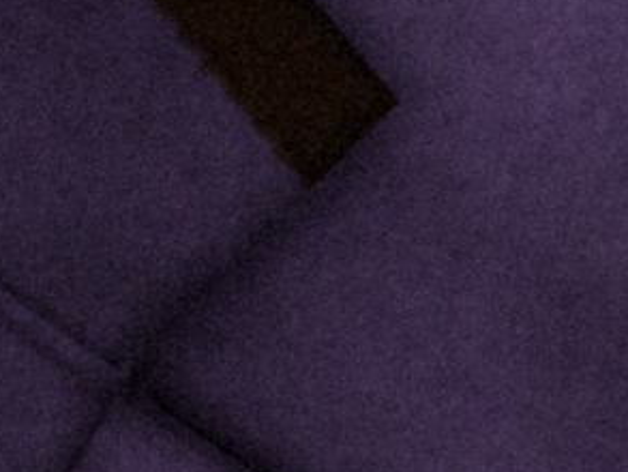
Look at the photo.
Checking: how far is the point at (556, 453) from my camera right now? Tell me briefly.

Close to 191 mm.

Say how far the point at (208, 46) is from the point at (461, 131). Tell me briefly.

Somewhere around 33 mm.

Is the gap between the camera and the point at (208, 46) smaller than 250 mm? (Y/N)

Y.

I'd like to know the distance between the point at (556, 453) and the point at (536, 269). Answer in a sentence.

My estimate is 25 mm.

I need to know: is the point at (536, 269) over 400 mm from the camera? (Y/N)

N.

